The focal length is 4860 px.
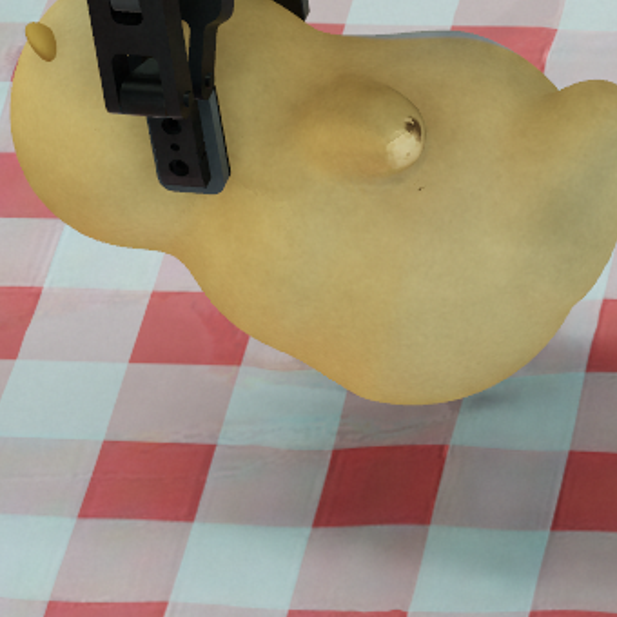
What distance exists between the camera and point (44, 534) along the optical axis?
161.6 cm

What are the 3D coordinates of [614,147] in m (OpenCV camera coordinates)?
(0.095, -0.050, 1.511)

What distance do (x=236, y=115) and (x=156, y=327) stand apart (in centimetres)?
19.3

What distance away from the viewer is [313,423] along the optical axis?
5.383 ft

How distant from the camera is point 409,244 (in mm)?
1502

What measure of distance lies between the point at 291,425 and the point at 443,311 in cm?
14.6

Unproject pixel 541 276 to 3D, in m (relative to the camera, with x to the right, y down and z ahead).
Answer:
(0.072, -0.010, 1.509)

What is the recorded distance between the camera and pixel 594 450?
5.281 ft

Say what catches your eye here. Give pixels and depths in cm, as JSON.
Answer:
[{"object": "yellow plush toy", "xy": [371, 186], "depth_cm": 150.1}]

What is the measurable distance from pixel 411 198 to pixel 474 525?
138mm

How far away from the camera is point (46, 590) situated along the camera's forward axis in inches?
62.76

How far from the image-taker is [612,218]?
1.517m

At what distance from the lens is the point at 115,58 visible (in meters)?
1.460

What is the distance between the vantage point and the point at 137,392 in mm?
1667
